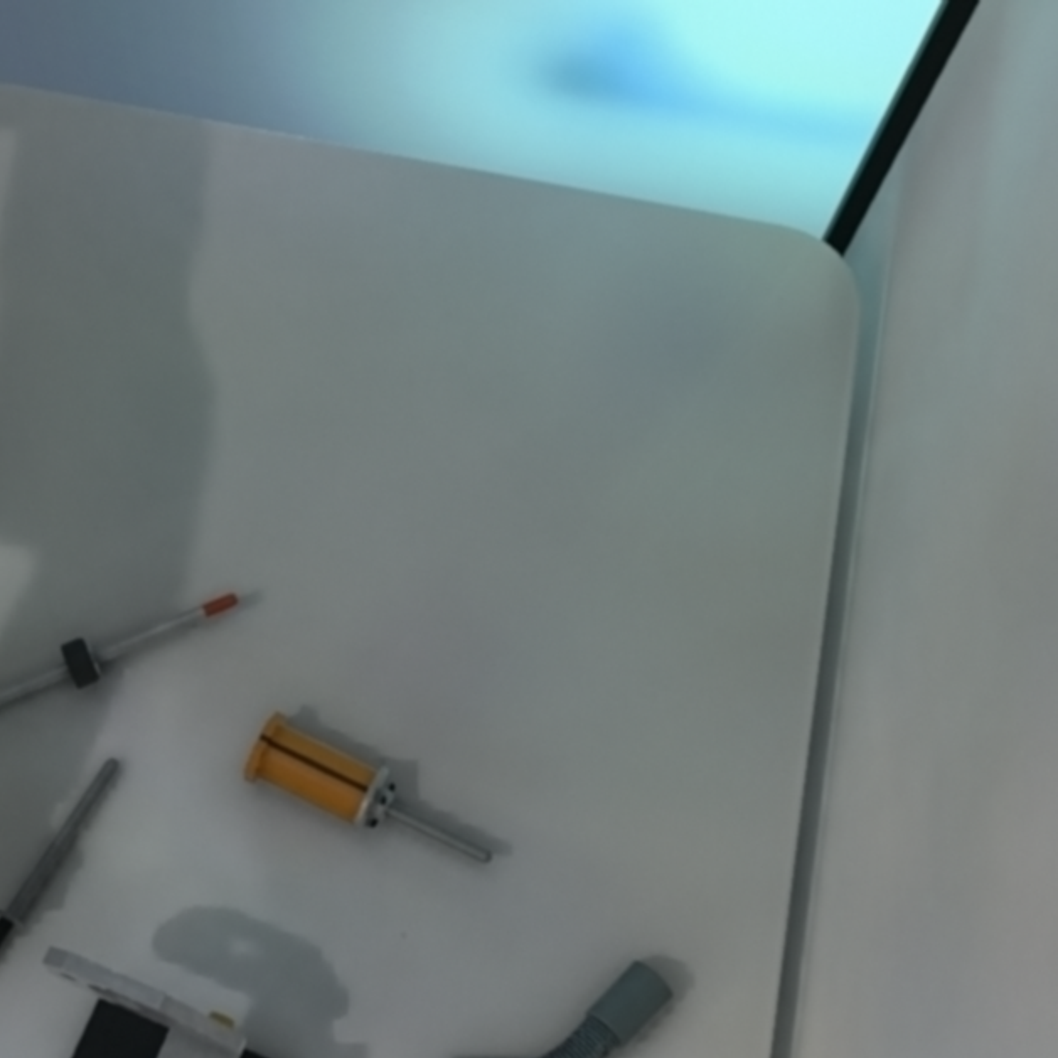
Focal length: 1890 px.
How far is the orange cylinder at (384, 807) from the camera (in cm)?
101.3
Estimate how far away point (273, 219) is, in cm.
116.1
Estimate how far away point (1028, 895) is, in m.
0.70
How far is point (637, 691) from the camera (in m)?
1.06
